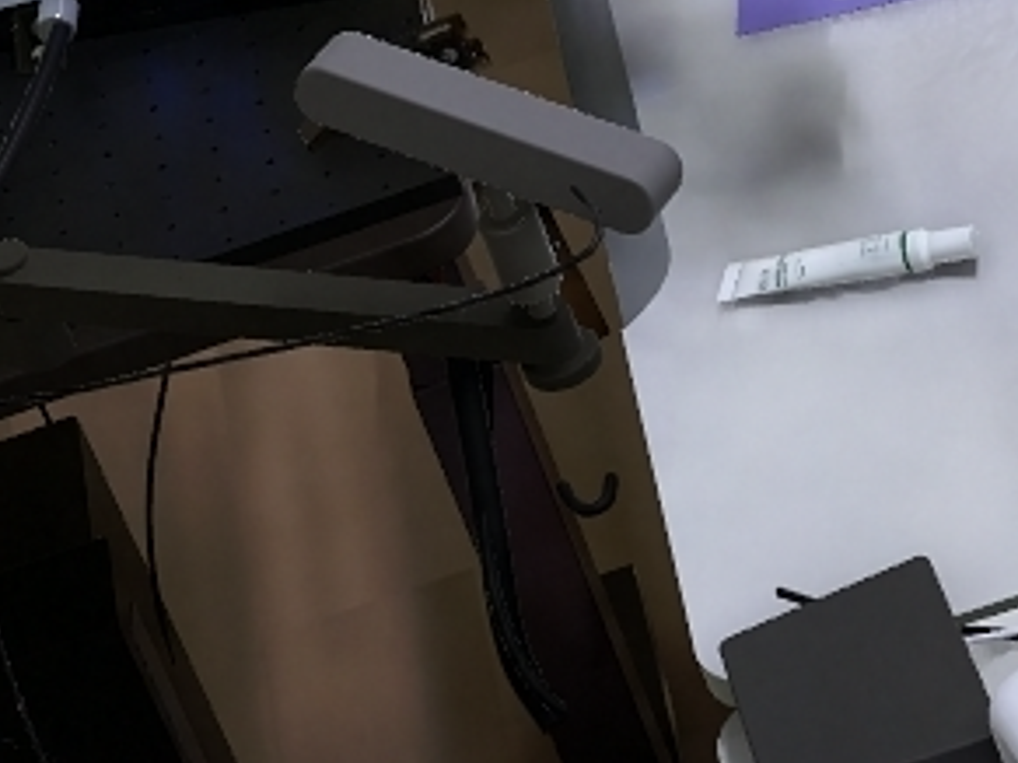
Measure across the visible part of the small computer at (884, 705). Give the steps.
Real size ~ 11.3 cm
Opposite edges: (752, 753), (979, 672)
Size in pixels = sqrt((979 - 752)**2 + (753 - 672)**2) = 241 px
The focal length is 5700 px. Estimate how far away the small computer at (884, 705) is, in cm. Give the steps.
Distance from the camera = focal length * real size / size in pixels = 5700 * 11.3 / 241 = 267.3 cm
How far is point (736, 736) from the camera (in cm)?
274.7
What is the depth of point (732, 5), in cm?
324.7
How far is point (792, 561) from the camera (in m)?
2.838
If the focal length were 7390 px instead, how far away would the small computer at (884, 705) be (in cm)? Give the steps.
Distance from the camera = focal length * real size / size in pixels = 7390 * 11.3 / 241 = 346.5 cm
